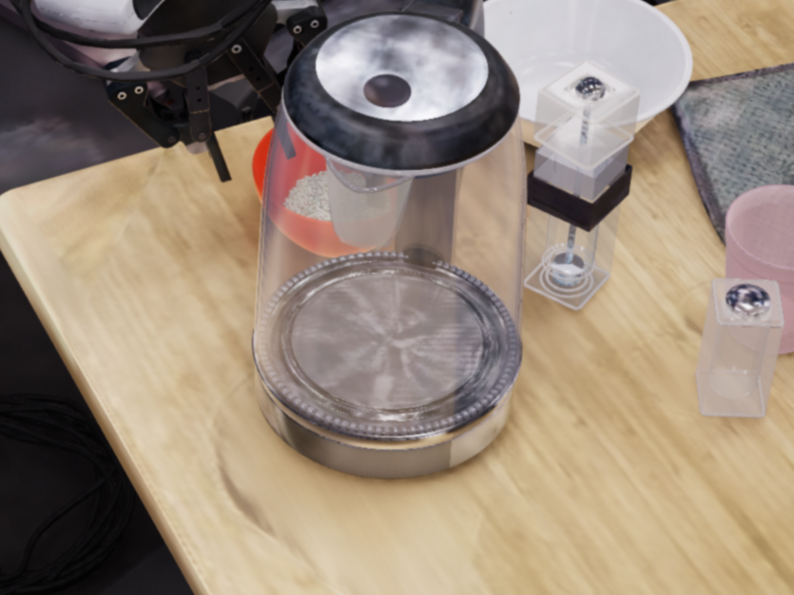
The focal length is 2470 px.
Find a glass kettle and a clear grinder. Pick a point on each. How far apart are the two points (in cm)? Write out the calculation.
Glass kettle: pixel (409, 144), depth ≈ 126.9 cm
Clear grinder: pixel (559, 256), depth ≈ 150.1 cm
Offset across the image ≈ 11.2 cm
Depth offset = 150.1 - 126.9 = 23.2 cm
Distance = sqrt(offset across the image^2 + depth offset^2) = sqrt(11.2^2 + 23.2^2) = 25.8 cm
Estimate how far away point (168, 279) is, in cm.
153.8
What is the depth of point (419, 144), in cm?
126.9
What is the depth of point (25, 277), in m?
1.546
